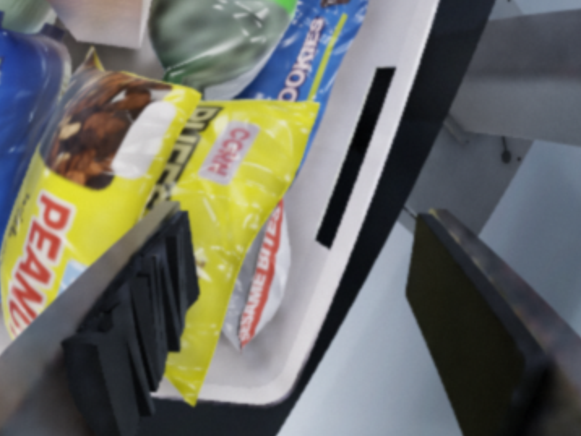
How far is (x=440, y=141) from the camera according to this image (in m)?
0.72

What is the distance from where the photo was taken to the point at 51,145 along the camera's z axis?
124 millimetres

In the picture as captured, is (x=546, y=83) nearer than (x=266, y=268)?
No

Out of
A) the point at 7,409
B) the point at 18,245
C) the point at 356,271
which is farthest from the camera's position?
the point at 356,271

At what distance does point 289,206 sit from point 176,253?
16.8cm

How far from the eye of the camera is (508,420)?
0.04 meters

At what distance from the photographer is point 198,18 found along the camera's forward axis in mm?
132

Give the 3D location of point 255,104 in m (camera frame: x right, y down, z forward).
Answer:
(-0.013, -0.042, 0.150)

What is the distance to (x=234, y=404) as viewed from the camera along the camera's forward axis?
0.593ft

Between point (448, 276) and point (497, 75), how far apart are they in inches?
21.99

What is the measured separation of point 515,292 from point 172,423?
0.28 m

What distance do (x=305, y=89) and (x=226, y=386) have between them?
14.8cm

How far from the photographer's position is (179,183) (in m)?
0.15

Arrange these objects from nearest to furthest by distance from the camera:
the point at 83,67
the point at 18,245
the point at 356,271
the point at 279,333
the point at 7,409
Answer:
the point at 7,409, the point at 18,245, the point at 83,67, the point at 279,333, the point at 356,271

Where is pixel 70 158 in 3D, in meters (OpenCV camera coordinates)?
(-0.068, -0.019, 0.117)

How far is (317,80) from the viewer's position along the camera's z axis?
194 millimetres

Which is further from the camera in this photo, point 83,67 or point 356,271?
point 356,271

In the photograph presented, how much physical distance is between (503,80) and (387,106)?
428 mm

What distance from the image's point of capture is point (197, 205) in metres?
0.14

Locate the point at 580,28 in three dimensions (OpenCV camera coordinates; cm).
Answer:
(37.0, -24.8, 41.0)

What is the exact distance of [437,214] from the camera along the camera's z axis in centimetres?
7.8

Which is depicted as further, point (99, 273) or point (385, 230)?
point (385, 230)

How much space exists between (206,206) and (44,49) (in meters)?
0.08
